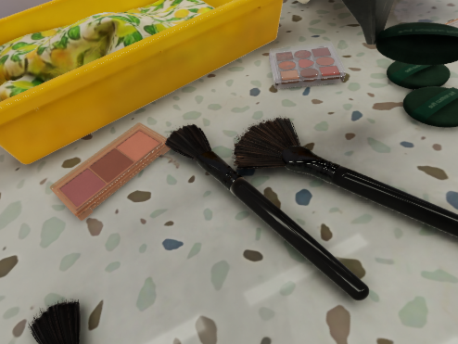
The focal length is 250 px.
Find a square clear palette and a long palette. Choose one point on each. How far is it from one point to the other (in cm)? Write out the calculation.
Square clear palette: pixel (305, 57), depth: about 27.9 cm
Long palette: pixel (108, 176), depth: about 21.5 cm
Gap in the image plane: about 23.9 cm
Depth gap = 27.9 - 21.5 = 6.4 cm
Distance = sqrt(gap in the image plane^2 + depth gap^2) = sqrt(23.9^2 + 6.4^2) = 24.7 cm
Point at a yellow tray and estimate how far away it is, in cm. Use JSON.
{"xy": [122, 71], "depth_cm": 24.5}
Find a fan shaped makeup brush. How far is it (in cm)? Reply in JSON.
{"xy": [279, 145], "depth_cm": 21.0}
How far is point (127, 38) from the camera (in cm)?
25.5
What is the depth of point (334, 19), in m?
0.348
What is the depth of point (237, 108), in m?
0.262
